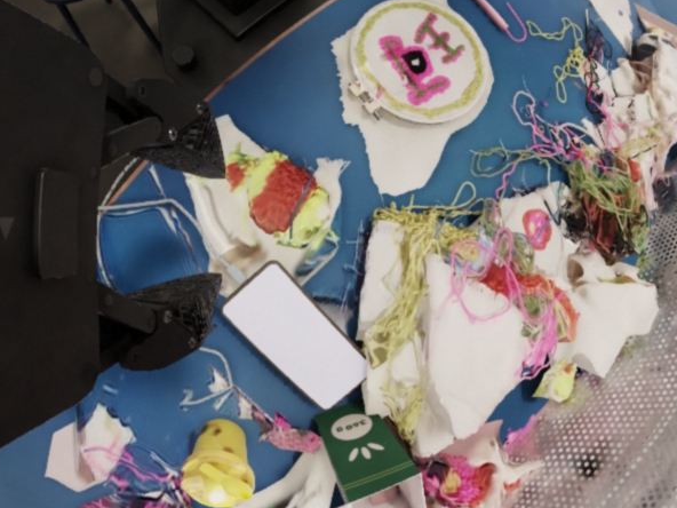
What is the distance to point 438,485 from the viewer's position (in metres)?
0.358

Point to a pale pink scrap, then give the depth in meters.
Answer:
(100, 467), 0.339 meters

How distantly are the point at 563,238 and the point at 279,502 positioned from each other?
1.702 ft

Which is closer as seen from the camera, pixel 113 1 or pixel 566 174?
pixel 566 174

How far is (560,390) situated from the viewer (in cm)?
40.6

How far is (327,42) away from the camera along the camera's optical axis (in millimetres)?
341

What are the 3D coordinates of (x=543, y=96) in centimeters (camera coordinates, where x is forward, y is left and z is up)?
(40.2, -27.7, 21.4)

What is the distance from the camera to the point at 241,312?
325 mm

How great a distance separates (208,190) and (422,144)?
22.7 centimetres

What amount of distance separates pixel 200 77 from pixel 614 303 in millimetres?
894

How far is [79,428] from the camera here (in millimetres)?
331

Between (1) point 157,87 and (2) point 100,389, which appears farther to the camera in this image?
(2) point 100,389

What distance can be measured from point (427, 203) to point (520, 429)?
38.6cm

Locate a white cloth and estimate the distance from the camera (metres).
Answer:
(487, 351), 0.322 metres

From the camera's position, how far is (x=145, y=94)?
9.9 centimetres

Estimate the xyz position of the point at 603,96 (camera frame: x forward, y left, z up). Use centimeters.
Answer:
(41.4, -40.6, 24.2)

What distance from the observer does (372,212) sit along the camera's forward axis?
37.4cm

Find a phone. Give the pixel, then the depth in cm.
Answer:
(303, 357), 34.2 cm

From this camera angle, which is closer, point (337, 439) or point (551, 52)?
point (337, 439)

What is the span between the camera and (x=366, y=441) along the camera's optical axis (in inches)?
12.78
